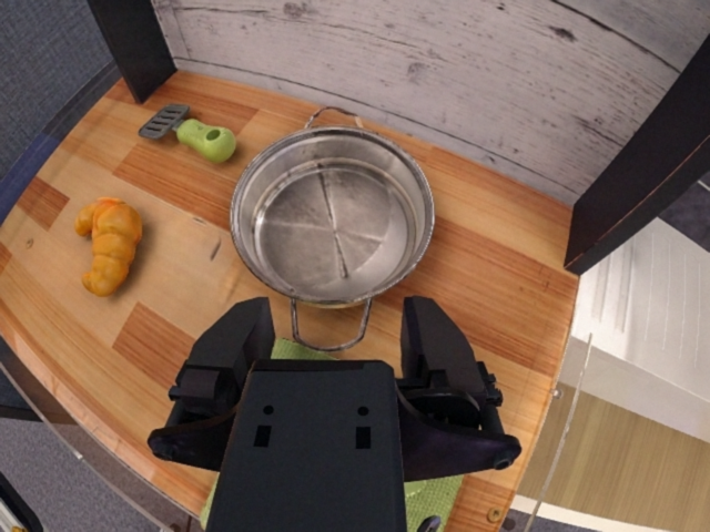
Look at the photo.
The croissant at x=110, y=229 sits 17 centimetres from the camera.
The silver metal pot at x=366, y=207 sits 20 centimetres from the camera.
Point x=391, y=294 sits 18 centimetres from the camera.
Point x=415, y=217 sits 19 centimetres from the camera.
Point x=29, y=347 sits 16 centimetres from the camera.
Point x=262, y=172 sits 18 centimetres from the camera.
